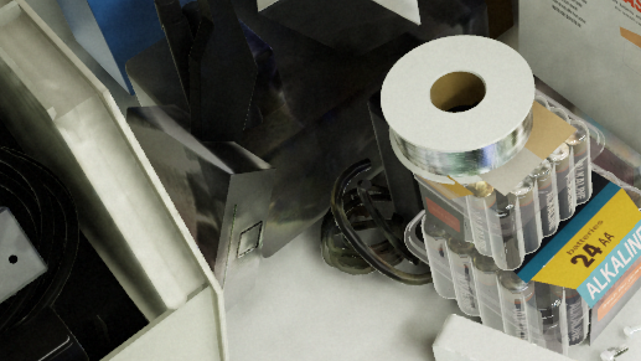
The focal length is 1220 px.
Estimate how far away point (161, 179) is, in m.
0.511
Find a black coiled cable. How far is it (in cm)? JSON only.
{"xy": [39, 176], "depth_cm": 48.8}
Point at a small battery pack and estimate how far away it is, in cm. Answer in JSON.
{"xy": [539, 192], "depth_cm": 46.9}
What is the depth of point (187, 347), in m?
0.471
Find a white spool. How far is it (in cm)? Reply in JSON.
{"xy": [501, 92], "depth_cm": 47.1}
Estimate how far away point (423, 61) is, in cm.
48.6
